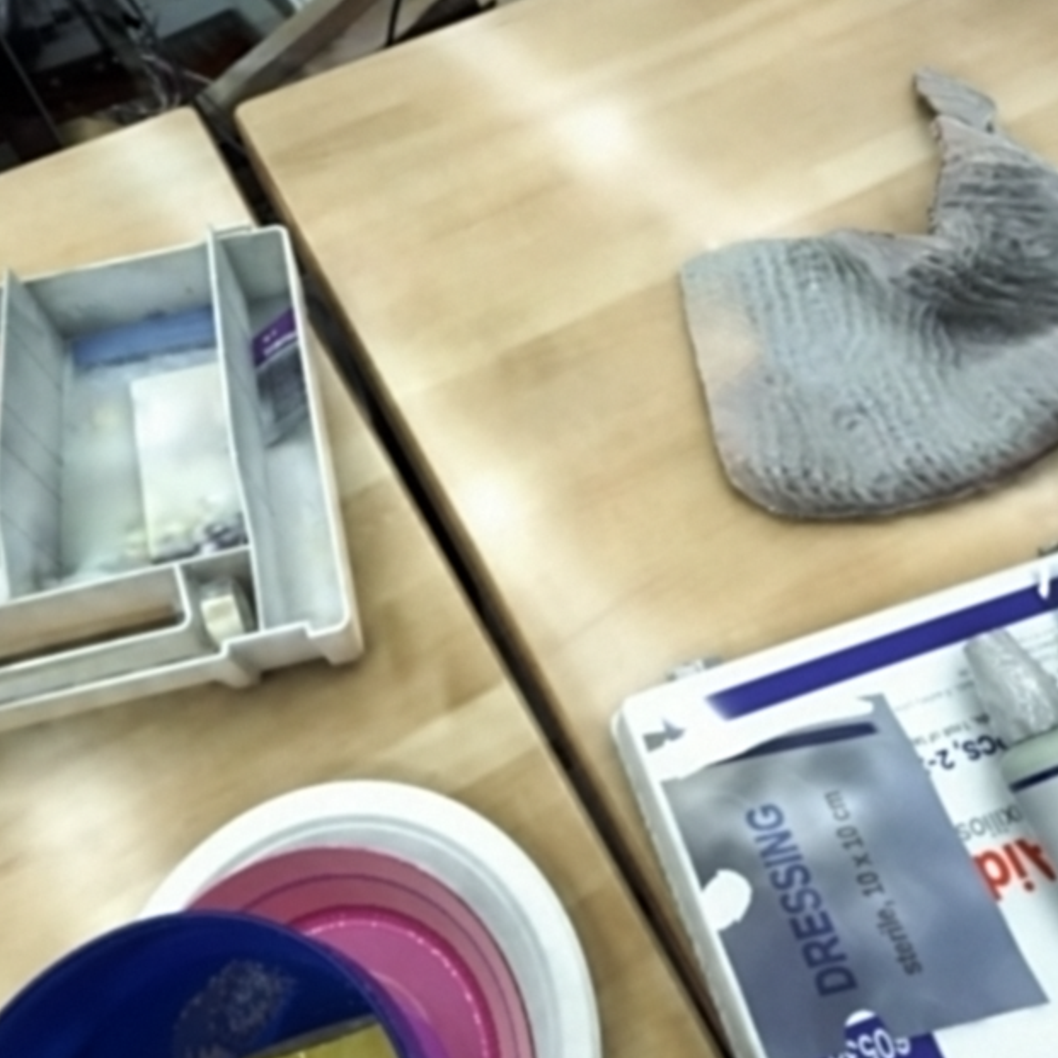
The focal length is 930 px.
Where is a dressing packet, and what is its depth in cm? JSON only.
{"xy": [818, 818], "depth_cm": 29.3}
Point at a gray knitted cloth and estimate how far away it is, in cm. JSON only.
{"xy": [1004, 319], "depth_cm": 39.7}
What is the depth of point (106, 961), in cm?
17.5
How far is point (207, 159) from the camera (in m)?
0.509
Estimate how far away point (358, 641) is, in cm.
34.7
